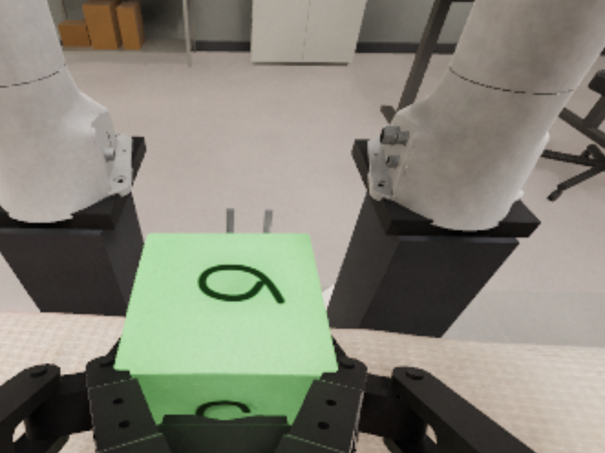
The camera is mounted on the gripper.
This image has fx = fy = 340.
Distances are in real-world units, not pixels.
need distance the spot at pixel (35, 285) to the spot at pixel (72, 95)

0.263 m

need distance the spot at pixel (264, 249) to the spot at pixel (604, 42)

0.368 m

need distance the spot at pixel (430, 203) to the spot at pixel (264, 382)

0.380 m

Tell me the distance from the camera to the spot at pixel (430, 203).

0.443 m

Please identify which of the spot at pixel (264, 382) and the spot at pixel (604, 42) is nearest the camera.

the spot at pixel (264, 382)

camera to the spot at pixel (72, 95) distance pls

0.348 m

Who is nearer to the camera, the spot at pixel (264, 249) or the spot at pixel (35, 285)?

the spot at pixel (264, 249)

